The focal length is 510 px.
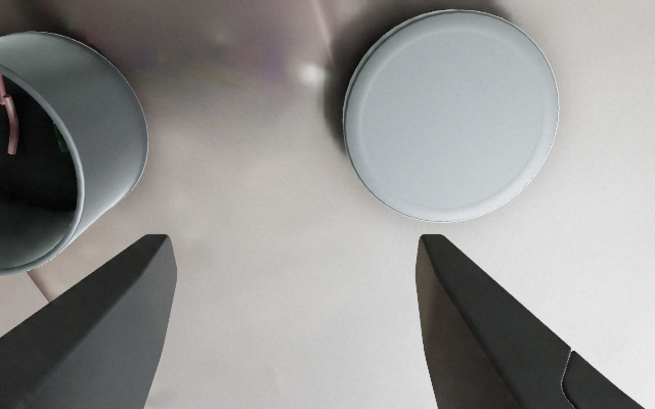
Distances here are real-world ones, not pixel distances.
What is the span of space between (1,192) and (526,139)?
16.7cm

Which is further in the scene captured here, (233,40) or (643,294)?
(643,294)

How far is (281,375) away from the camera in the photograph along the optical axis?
0.199 metres

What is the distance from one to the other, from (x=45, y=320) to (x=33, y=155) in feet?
0.381

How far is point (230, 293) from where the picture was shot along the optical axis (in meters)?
0.185

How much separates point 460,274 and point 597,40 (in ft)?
0.372

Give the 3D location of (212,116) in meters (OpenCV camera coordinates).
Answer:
(-0.037, -0.028, 0.161)

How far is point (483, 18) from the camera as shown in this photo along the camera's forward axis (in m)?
0.140

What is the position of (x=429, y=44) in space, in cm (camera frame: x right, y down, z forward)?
(2.9, -4.5, 14.2)

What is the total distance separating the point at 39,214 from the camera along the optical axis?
0.165m

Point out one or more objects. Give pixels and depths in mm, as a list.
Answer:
- red offcut (11,140): 156 mm
- round grey lid (417,130): 151 mm

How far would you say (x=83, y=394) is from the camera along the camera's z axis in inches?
2.55

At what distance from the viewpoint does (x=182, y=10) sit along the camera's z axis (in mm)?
150

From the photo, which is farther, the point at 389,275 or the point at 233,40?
the point at 389,275

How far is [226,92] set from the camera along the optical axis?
158 millimetres

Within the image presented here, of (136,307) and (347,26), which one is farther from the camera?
(347,26)

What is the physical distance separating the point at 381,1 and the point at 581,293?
0.125m

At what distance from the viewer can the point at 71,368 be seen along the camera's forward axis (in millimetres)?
62
